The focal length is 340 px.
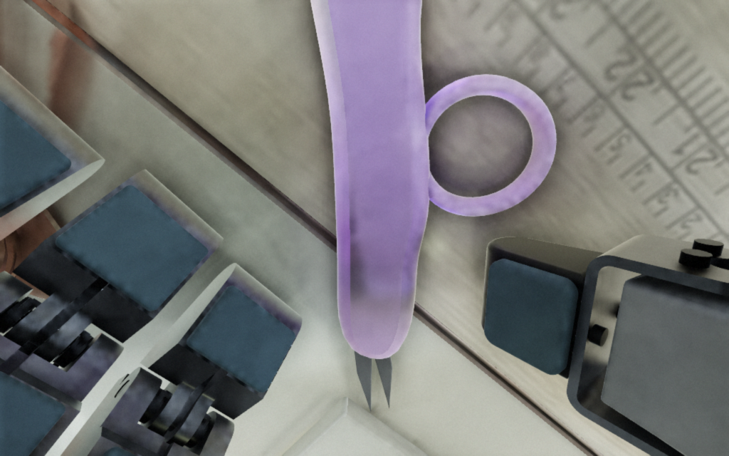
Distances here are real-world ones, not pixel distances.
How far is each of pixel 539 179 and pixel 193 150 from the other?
90mm

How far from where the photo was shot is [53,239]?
6.5 cm

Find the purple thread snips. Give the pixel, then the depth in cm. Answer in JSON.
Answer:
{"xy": [379, 61], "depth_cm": 6.9}

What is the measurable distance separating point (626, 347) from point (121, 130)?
0.129 m

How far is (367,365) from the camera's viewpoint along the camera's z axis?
10.5 cm

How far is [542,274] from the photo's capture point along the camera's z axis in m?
0.070

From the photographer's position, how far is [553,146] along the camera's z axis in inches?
2.98

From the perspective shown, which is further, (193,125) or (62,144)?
(193,125)

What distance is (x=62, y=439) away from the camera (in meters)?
0.128

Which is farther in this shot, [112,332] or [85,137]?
[85,137]

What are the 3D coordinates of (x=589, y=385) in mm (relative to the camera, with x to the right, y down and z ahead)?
(48, 34, 74)

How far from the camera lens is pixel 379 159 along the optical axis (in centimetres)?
7.6

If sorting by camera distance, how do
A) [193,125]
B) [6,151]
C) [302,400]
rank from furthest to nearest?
[302,400] > [193,125] > [6,151]

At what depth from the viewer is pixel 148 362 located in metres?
0.079

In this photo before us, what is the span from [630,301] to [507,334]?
0.083 feet

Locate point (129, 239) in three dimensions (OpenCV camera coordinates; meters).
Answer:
(-0.049, 0.002, 0.072)

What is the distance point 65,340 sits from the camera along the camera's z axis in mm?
67

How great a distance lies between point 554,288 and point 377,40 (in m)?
0.060
